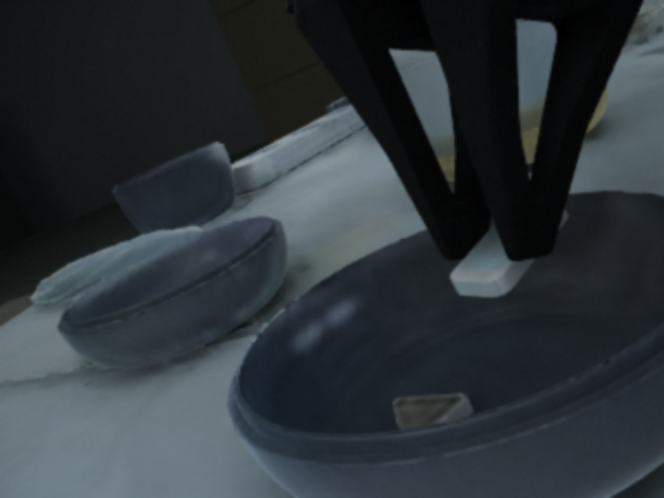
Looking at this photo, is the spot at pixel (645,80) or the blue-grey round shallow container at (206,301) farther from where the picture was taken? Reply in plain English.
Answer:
The spot at pixel (645,80) is further away.
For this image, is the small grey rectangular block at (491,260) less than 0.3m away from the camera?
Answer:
Yes.
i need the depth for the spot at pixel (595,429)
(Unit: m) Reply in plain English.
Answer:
Estimated at 0.123m.
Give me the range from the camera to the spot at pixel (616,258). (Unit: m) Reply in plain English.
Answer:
It's about 0.217m away.
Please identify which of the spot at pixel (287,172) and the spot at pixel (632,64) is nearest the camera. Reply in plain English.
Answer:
That would be the spot at pixel (632,64).
